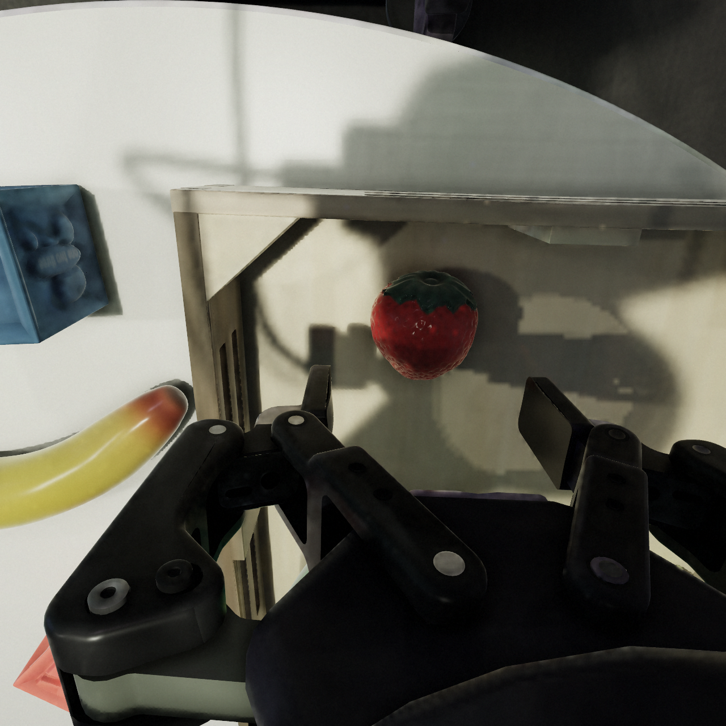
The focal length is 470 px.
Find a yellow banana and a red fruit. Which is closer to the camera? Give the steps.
Yellow banana: pixel (52, 481), depth ≈ 22.0 cm
Red fruit: pixel (429, 320), depth ≈ 18.0 cm
Compare the depths: 18.0 < 22.0
Closer: red fruit
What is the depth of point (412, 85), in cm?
18.8
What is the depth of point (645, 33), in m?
0.80
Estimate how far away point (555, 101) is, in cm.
19.0
